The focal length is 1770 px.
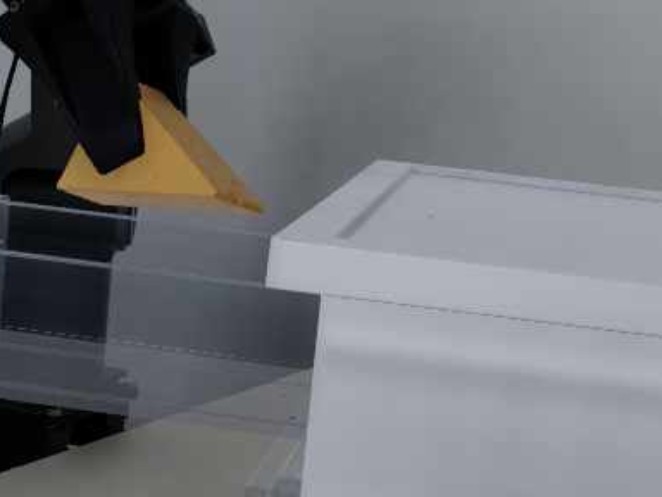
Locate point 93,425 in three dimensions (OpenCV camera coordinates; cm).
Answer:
(-16.7, 12.4, 124.7)

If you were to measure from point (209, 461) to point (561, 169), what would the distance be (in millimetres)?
479

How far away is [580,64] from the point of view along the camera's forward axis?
1512mm

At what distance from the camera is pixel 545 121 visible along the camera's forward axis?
1530 millimetres

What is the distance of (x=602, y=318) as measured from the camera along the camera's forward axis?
0.607 m

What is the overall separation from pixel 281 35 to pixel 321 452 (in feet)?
3.433

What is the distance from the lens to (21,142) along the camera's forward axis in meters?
1.160

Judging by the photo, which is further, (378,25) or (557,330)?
(378,25)

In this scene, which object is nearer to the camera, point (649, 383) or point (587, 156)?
point (649, 383)

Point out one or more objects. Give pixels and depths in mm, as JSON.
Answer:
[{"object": "yellow wedge", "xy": [174, 171], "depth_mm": 665}]

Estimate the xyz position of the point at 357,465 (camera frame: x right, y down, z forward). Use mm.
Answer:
(9, 76, 625)

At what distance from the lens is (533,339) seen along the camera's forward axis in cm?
61.1

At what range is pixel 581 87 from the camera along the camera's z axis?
1.513m

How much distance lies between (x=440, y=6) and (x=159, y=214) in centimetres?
35.3

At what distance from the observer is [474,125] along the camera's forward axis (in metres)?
1.559

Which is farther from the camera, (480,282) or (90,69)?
(90,69)

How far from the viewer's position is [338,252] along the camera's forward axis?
2.022 feet

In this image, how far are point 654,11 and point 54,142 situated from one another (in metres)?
0.568
